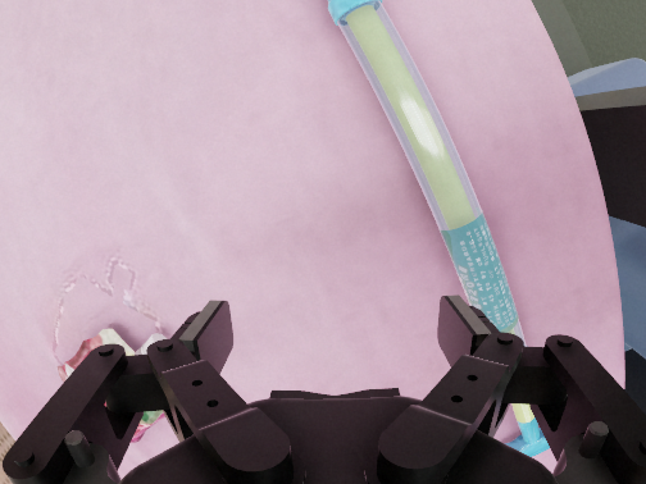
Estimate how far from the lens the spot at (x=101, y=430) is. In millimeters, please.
73 mm.

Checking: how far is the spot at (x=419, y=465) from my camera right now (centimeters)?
4.8 cm.

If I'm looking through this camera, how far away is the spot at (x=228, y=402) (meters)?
0.069 m.

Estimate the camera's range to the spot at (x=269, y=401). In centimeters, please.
7.8 cm.

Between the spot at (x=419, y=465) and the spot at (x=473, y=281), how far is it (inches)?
6.9 in.

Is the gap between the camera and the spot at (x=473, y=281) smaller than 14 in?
Yes.

